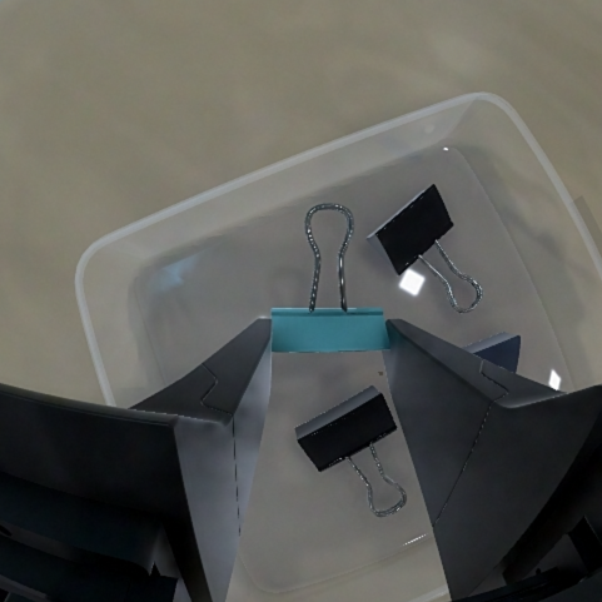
direct distance the teal binder clip located at [292, 328]–the large black binder clip located at [403, 240]	60 millimetres
farther of the teal binder clip located at [292, 328] and the large black binder clip located at [403, 240]	The large black binder clip
estimated 3D distance, the point at [532, 114] to the point at [494, 9]	86 millimetres
lens-to-point at [494, 9] distance	170 millimetres
